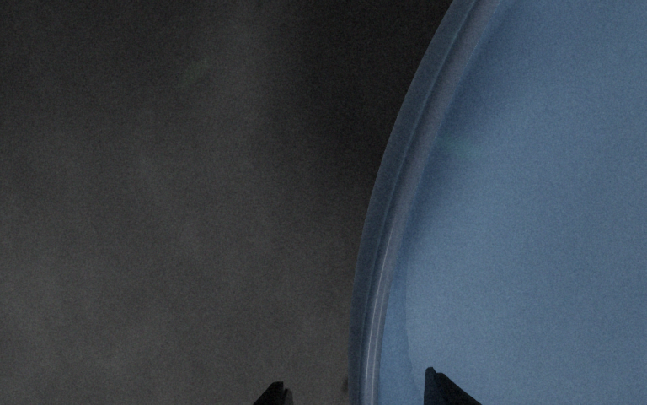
> For a student exercise: find the displacement, in the gripper frame, from the fingertips to point (246,185).
Left: 25 millimeters, then up: 8 millimeters, then forward: 87 millimeters
> how far r the fingers from point (152,287)
Approximately 90 millimeters
> What lateral offset do the fingertips have to make up to be aligned with point (568,287)?
Right: 50 millimeters
> What's the remaining forward stroke to point (568,287)?
Approximately 52 millimeters
